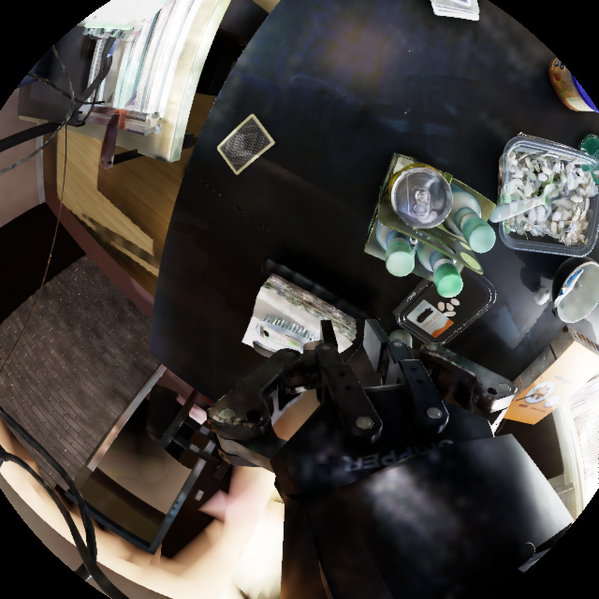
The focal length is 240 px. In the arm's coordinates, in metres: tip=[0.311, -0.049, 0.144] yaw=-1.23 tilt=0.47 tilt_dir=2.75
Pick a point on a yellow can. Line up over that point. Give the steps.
Yellow can: at (430, 208)
Where the gripper would land: (370, 224)
Offset right in the image ~ 0.052 m
Offset up in the image ~ 0.076 m
Image right, in the arm's axes = (cos(yaw), sin(yaw)) = (cos(-1.23), sin(-1.23)) = (0.334, -0.942)
Image up, in the arm's axes = (-sin(yaw), cos(yaw)) = (0.942, 0.334)
Move = offset right * image right + offset up * image up = 0.052 * (0.334, -0.942) + 0.076 * (0.942, 0.334) = (0.089, -0.024) m
Goal = tip + move = (0.311, -0.049) + (0.089, -0.024) = (0.400, -0.073) m
Length of the move = sqrt(0.089**2 + (-0.024)**2) = 0.092 m
Lined up to begin with (within 0.02 m)? 0.092 >= 0.02, so no
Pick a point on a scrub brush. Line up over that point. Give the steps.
Scrub brush: at (274, 336)
Where the gripper would land: (370, 224)
Offset right in the image ~ -0.121 m
Offset up in the image ~ -0.166 m
Image right, in the arm's axes = (cos(yaw), sin(yaw)) = (cos(-1.23), sin(-1.23)) = (0.334, -0.942)
Image up, in the arm's axes = (-sin(yaw), cos(yaw)) = (0.942, 0.334)
Move = offset right * image right + offset up * image up = -0.121 * (0.334, -0.942) + (-0.166) * (0.942, 0.334) = (-0.197, 0.059) m
Goal = tip + move = (0.311, -0.049) + (-0.197, 0.059) = (0.114, 0.010) m
Length of the move = sqrt((-0.197)**2 + 0.059**2) = 0.206 m
Lined up to begin with (within 0.02 m)? 0.206 >= 0.02, so no
